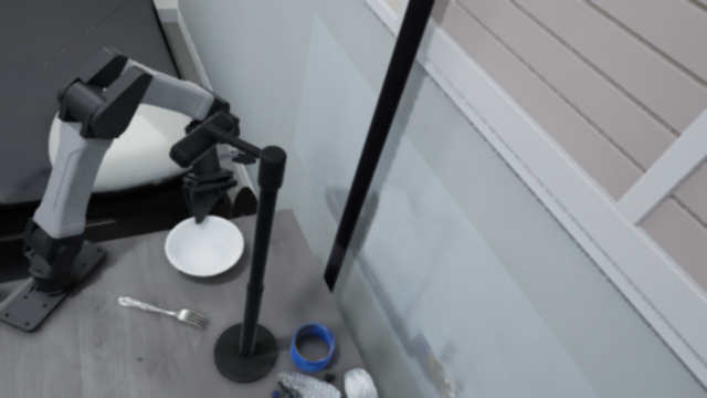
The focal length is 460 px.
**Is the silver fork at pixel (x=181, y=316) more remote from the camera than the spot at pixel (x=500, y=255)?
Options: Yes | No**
Yes

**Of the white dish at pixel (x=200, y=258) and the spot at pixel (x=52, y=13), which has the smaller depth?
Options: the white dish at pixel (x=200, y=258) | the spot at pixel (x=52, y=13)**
the white dish at pixel (x=200, y=258)

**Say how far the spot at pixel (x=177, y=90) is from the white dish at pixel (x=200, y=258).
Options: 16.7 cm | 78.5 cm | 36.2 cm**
36.2 cm

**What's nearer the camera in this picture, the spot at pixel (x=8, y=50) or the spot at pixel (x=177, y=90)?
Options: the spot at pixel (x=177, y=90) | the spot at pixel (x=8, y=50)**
the spot at pixel (x=177, y=90)

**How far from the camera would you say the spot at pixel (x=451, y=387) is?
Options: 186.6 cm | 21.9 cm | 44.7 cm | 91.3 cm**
91.3 cm

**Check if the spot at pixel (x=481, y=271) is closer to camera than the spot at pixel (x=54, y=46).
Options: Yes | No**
Yes

